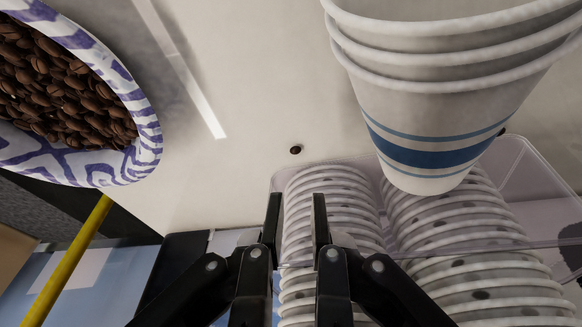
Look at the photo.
Query: Compare the depth of the stack paper cups at column 442, row 147 and point column 45, row 151. Which is farther?
Result: Probably point column 45, row 151.
Query: distance from point column 468, row 156 to the stanchion at column 97, row 218?
Result: approx 1579mm
Query: How far back from the lens is point column 280, row 284?
Result: It's about 197mm away.
Query: Please tell me the depth of the stanchion at column 97, row 218 as seen from the camera.
Result: Looks like 1283mm.
Query: If I'm looking through this camera, how far away is point column 124, row 119?
Result: That's 182mm.
Query: Is point column 165, row 38 in front of point column 468, row 156, as seen from the camera?
Result: Nope
